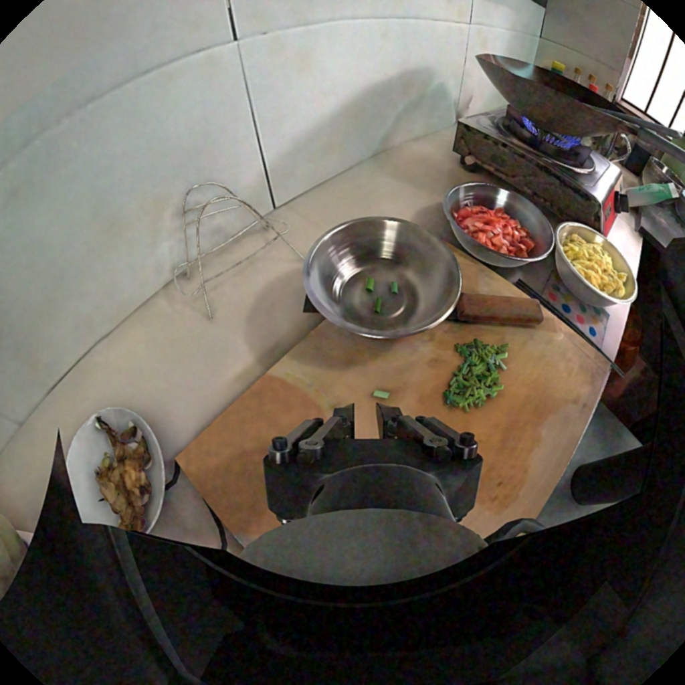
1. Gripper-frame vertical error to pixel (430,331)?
5.1 centimetres up.
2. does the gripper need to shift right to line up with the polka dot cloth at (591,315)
Yes.
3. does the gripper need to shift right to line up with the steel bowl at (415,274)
Yes.
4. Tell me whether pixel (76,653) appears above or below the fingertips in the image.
Below.
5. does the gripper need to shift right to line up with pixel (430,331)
Yes.
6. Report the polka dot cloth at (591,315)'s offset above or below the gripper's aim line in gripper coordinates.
7.7 centimetres up.
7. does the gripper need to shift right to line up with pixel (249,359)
No.
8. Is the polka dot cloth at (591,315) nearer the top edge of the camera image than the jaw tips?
Yes.
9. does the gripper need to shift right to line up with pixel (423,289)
Yes.
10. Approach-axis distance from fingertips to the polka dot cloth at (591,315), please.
15.6 centimetres.
